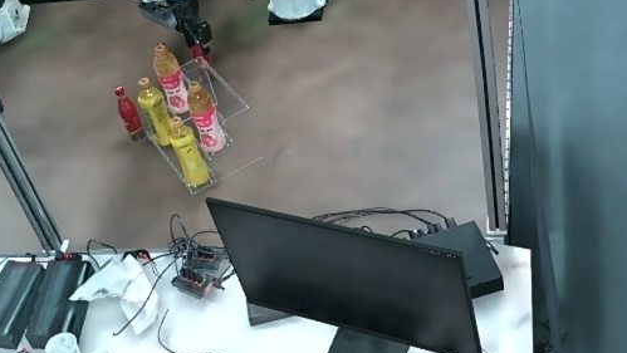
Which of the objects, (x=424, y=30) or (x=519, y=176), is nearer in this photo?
(x=424, y=30)

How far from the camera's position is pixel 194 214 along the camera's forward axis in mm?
2740

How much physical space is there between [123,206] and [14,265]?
0.333 meters

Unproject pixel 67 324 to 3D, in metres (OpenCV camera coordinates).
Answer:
(-0.590, 0.355, 2.473)

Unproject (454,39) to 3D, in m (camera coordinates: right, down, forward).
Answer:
(0.411, -0.400, 3.058)

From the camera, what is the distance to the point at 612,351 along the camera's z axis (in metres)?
3.028

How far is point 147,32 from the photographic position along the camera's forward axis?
3.416 m

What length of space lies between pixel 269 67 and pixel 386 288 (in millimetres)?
1275

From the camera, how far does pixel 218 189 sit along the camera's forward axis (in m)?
2.792

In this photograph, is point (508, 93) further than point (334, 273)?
Yes

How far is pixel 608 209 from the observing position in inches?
134.90

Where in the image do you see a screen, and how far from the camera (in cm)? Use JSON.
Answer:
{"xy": [332, 263], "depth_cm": 204.6}

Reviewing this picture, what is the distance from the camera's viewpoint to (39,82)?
131.20 inches

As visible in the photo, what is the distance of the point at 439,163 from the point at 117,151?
0.942m

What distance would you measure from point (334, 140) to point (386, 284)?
886 millimetres

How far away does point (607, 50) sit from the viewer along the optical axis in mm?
4006

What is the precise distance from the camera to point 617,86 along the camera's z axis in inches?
151.59

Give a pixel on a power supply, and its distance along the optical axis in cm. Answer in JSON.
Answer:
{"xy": [59, 284], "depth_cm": 257.9}

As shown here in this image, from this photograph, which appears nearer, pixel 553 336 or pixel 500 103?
pixel 553 336
